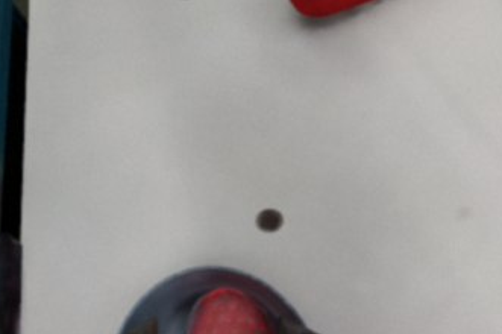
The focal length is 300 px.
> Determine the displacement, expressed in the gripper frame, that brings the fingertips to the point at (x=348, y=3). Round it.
right by 12 cm; up by 26 cm; forward by 9 cm
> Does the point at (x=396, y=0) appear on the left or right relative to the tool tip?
right
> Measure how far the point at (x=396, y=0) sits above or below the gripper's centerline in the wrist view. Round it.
up by 28 cm
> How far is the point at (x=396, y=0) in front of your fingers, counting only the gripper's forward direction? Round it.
12 cm
